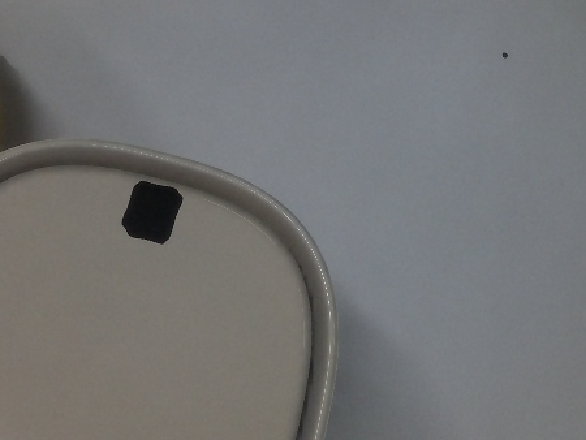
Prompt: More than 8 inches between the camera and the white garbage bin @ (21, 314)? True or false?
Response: True

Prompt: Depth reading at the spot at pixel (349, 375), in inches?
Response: 16.6 inches

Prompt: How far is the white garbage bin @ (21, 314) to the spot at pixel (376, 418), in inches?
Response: 7.8 inches

